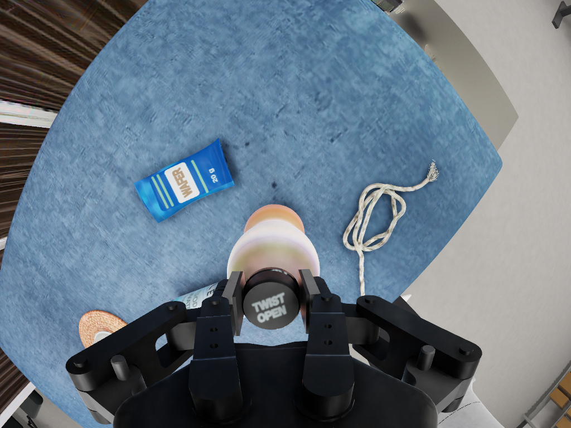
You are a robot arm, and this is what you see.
Give the range difference of the blue snack packet seen at (185, 185) relative to the point at (302, 374).
1. 14.8 cm
2. 23.8 cm
Answer: 2
Give the range difference of the point at (54, 84) relative to the point at (294, 122).
1. 4.7 cm
2. 7.8 cm
Answer: 2
Give the range difference of the knotted rope seen at (391, 190) relative to the point at (300, 370).
1. 27.0 cm
2. 19.2 cm
Answer: 1
